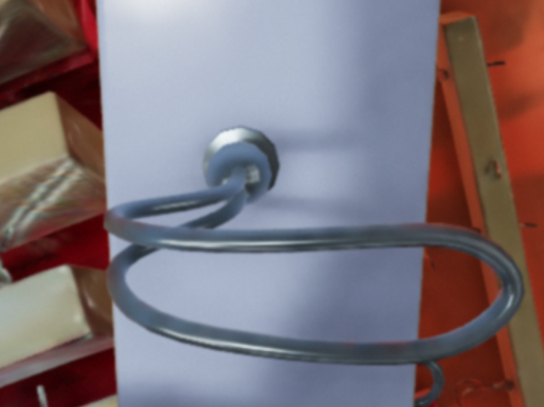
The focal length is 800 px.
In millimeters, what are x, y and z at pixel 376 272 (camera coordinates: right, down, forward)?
(11, 7, 86)

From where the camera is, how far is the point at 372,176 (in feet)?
0.27

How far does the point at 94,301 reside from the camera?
0.573 feet

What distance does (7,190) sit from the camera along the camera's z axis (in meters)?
0.17

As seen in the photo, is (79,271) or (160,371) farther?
(79,271)

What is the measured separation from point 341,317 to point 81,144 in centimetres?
9.7

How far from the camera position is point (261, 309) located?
88 mm

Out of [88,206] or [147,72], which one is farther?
[88,206]

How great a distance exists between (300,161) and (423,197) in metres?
0.01

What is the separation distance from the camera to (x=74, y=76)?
0.777ft

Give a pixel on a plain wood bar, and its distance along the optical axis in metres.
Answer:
[490,196], 0.369 metres

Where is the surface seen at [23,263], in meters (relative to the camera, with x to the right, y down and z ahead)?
(-0.069, 0.017, 0.223)

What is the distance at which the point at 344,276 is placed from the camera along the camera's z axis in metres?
0.09

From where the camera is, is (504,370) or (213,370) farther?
(504,370)

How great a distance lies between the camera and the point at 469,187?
38.8cm

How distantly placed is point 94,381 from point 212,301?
148 millimetres

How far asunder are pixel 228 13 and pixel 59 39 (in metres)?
0.10

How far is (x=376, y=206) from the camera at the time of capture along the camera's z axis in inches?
3.31
